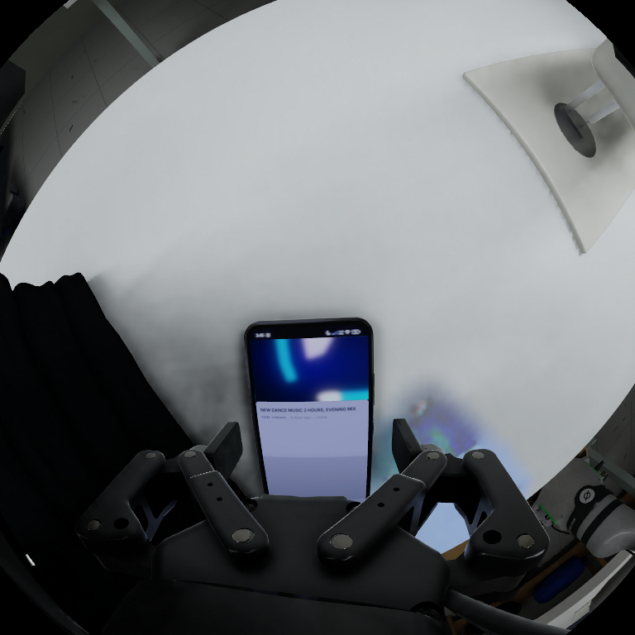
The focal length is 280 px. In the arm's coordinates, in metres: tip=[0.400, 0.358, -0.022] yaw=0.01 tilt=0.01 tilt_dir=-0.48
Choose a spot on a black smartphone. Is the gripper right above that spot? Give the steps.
Black smartphone: pixel (330, 437)
Where the gripper would land: (317, 422)
Error right in the picture ~ 0.008 m
Error up in the picture ~ -0.011 m
Picture right, in the arm's axes = (cos(yaw), sin(yaw)) = (cos(0.01), sin(0.01)) = (1.000, 0.010)
Picture up, in the arm's axes = (-sin(yaw), cos(yaw)) = (-0.010, 1.000)
Move = error right * picture right + error up * picture up = 0.008 * (1.000, 0.010) + (-0.011) * (-0.010, 1.000) = (0.008, -0.011) m
Goal = tip + move = (0.400, 0.358) + (0.008, -0.011) = (0.408, 0.347) m
Length of the move = sqrt(0.008**2 + (-0.011)**2) = 0.014 m
Lined up (within 0.02 m)? 0.014 < 0.02, so yes
